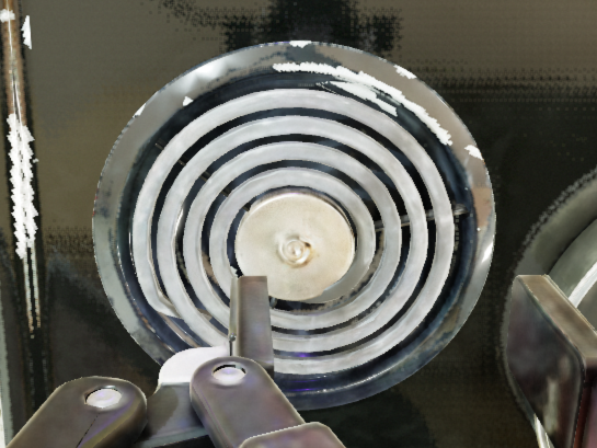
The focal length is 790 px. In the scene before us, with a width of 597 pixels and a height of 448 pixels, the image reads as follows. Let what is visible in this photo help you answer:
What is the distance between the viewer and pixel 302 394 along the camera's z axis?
0.394 m

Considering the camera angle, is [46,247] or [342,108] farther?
[46,247]

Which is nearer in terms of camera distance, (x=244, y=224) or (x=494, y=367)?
(x=244, y=224)

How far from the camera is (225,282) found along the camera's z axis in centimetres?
36.5

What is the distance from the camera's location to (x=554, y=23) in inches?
13.37

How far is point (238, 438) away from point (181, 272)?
302 millimetres

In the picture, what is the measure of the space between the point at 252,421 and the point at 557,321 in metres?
0.065

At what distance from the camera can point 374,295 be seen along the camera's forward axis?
36.7cm

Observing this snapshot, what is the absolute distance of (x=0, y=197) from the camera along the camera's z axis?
0.352m

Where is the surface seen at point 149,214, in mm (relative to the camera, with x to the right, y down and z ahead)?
(-67, -4, 354)

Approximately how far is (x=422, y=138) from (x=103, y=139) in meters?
0.145

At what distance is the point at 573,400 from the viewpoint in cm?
13.6

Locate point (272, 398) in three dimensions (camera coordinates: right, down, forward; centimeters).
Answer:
(-0.4, 2.5, 11.3)

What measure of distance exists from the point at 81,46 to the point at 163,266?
105 mm

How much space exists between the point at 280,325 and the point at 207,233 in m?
0.067

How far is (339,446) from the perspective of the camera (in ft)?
0.317

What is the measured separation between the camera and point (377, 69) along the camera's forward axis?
1.118ft

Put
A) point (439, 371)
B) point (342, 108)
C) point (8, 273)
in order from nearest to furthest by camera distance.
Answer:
point (342, 108) → point (8, 273) → point (439, 371)

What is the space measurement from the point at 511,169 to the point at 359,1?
104mm

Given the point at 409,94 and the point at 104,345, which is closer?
the point at 409,94

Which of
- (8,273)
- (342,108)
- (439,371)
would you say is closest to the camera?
(342,108)

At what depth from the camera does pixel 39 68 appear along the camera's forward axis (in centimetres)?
34.0

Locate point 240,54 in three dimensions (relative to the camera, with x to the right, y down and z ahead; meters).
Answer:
(-0.025, -0.073, 0.338)
